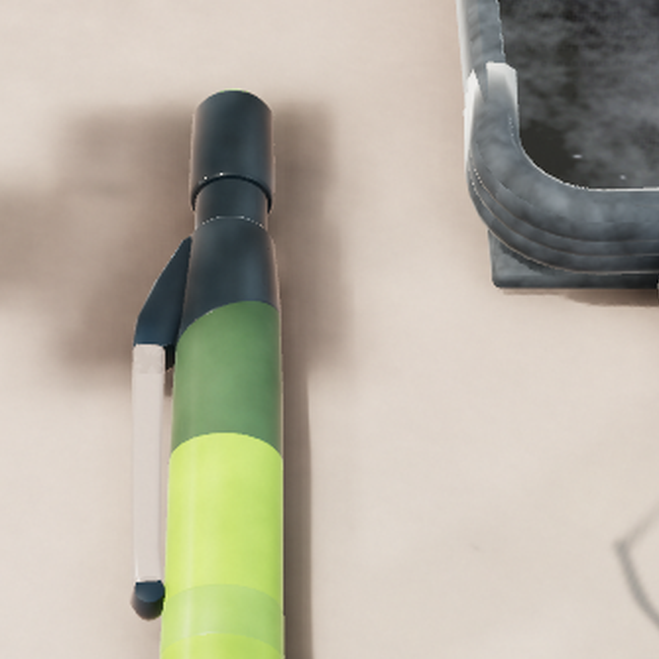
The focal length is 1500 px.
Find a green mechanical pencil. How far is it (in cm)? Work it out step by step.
Position in the image: (235, 404)
Opposite edges: (130, 482), (283, 480)
Size in pixels = sqrt((283 - 130)**2 + (482 - 480)**2) = 153 px
Physical size ~ 1.5 cm
Depth = focal length * physical size / size in pixels = 1500 * 1.5 / 153 = 14.7 cm
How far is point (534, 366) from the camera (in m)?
0.162
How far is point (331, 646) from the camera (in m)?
0.143
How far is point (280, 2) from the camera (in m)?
0.203
